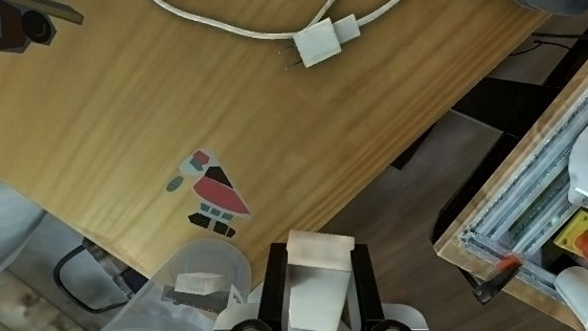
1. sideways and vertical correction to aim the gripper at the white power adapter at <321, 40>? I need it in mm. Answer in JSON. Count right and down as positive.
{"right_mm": 4, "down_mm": -70}
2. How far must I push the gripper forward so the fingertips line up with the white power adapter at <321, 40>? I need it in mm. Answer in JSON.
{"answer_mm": 166}
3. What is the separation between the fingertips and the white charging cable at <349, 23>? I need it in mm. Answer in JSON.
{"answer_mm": 191}
